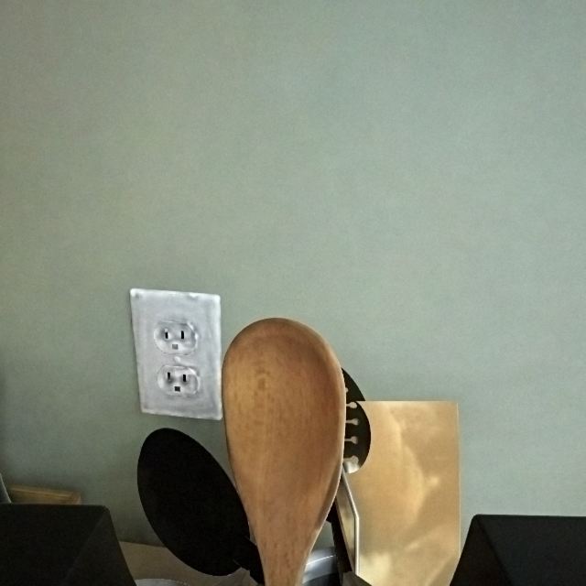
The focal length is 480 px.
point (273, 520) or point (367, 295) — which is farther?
point (367, 295)

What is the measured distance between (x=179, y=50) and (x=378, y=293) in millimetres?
200

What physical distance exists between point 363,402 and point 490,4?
0.23 meters

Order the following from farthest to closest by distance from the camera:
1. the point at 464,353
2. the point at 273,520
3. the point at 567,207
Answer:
the point at 464,353 > the point at 567,207 > the point at 273,520

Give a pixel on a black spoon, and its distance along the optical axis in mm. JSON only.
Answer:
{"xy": [208, 527], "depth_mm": 279}

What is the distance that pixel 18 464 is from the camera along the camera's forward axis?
1.462 ft

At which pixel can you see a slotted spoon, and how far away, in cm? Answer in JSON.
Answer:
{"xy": [355, 392], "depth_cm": 29.1}

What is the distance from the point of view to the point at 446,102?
0.28 meters

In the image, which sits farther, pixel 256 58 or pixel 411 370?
pixel 411 370

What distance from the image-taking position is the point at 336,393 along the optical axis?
202 mm

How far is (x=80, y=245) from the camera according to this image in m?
0.35

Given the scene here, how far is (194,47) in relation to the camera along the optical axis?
0.945 feet

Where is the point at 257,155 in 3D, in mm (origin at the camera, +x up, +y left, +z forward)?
(88, 23, 309)

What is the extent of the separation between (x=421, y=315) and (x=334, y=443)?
0.16 m

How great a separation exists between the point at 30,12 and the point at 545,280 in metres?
0.36

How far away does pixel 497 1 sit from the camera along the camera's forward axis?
0.26m

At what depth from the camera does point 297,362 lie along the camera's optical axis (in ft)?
0.71

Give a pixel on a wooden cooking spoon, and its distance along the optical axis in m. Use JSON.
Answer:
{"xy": [272, 368], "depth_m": 0.224}

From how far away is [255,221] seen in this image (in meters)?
0.33

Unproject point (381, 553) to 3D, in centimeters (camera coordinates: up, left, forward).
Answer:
(-12.9, -4.4, 23.8)
